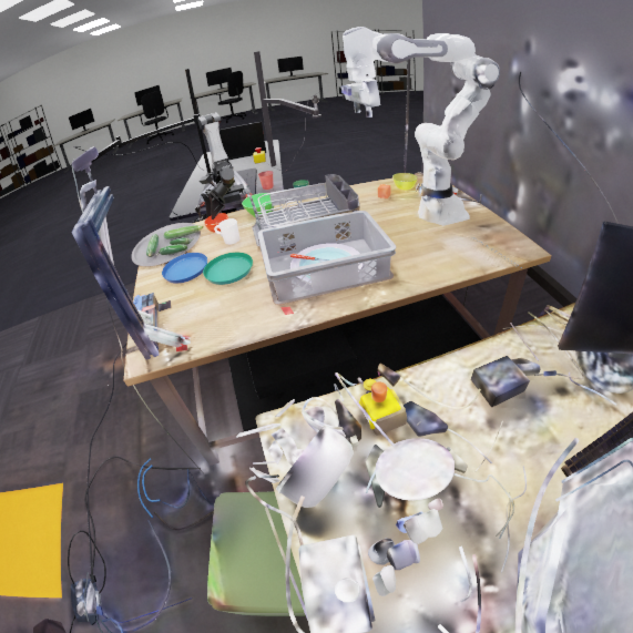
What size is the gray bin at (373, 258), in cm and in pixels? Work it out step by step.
Physical size ≈ 39.8 cm
Opposite edges: (265, 268), (391, 239)
Size in the image = sqrt((391 - 265)^2 + (268 - 239)^2) = 129 px
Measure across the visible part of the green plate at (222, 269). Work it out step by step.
Physical size ≈ 18.6 cm
Opposite edges: (204, 276), (252, 260)
Size in the image = sqrt((252 - 204)^2 + (276 - 260)^2) = 51 px
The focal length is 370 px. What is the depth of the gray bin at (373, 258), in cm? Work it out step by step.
Depth = focal length * physical size / size in the image = 370 * 39.8 / 129 = 114.2 cm
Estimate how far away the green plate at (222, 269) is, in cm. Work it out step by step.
Depth = focal length * physical size / size in the image = 370 * 18.6 / 51 = 134.9 cm
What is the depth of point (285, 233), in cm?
126.9
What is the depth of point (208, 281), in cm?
123.6
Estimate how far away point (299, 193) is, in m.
1.529
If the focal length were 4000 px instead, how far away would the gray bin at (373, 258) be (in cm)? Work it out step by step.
Depth = focal length * physical size / size in the image = 4000 * 39.8 / 129 = 1234.1 cm
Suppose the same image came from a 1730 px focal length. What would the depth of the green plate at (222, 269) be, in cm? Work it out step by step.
Depth = focal length * physical size / size in the image = 1730 * 18.6 / 51 = 630.9 cm
